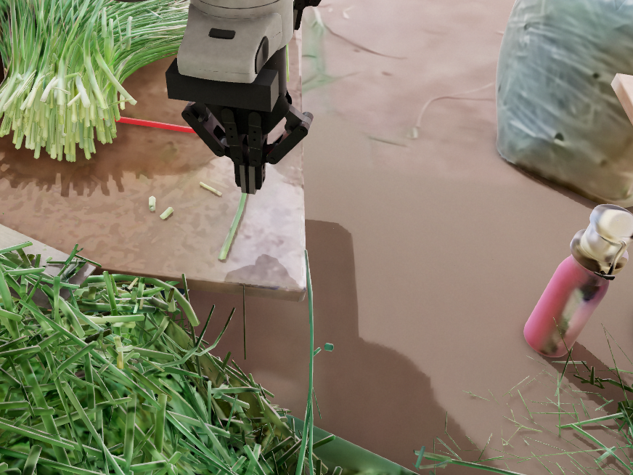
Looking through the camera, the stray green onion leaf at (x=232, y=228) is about 35.9 inches away.
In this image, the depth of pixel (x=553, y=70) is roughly 61.2 inches.
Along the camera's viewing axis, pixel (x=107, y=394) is 29.2 inches out.
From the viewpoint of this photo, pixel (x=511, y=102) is 64.0 inches away.
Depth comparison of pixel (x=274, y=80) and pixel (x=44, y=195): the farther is pixel (x=44, y=195).
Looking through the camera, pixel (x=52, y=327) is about 29.9 inches away.
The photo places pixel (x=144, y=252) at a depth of 34.1 inches.
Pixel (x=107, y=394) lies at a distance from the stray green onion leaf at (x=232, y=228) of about 9.5 inches.
